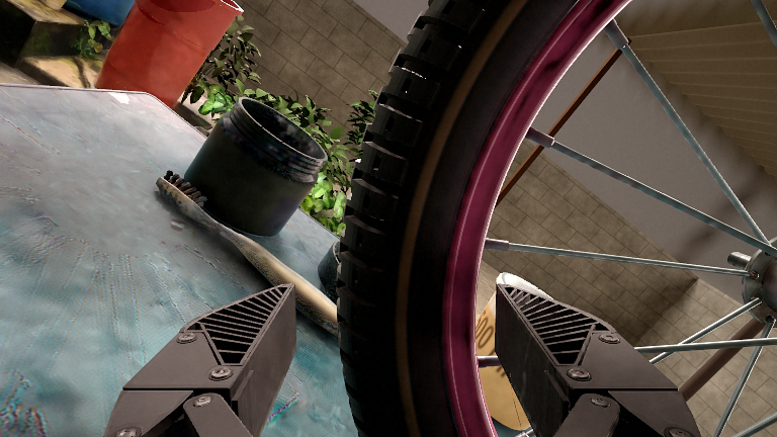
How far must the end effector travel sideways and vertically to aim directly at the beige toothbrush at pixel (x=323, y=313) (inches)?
1.8 in left / 2.2 in down.
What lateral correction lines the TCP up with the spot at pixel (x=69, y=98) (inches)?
9.5 in left.
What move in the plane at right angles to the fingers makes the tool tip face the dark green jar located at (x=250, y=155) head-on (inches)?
4.0 in left / 1.9 in up.
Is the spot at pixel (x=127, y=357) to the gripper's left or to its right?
Left.
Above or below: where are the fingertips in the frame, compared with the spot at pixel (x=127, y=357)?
Above.
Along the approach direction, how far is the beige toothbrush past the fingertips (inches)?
Roughly 5.0 in.
